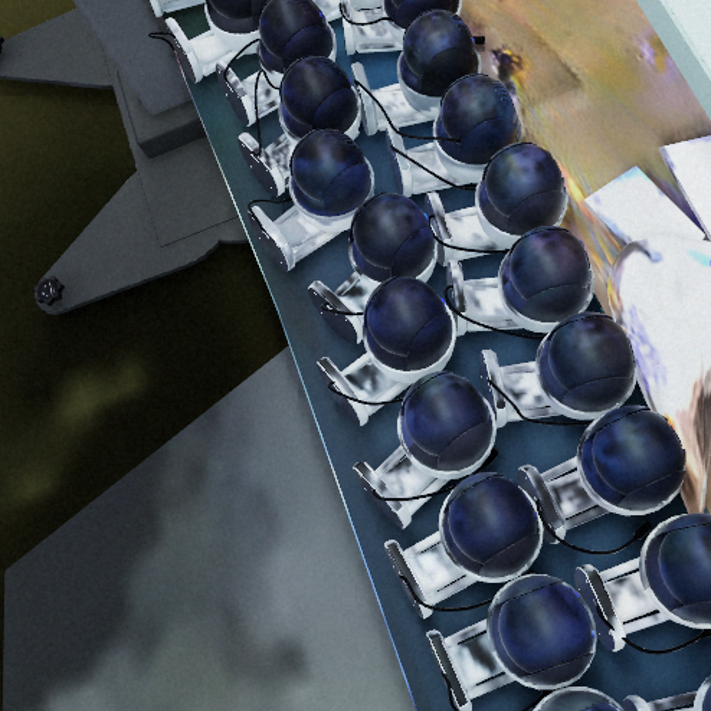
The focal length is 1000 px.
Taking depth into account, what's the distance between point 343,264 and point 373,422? 0.7 ft
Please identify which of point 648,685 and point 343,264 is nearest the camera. point 648,685
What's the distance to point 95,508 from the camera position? 6.8 ft
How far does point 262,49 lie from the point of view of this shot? 4.3 ft
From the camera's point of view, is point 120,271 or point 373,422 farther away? point 120,271
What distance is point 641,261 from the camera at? 3.9 ft
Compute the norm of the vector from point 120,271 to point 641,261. 4.2 ft
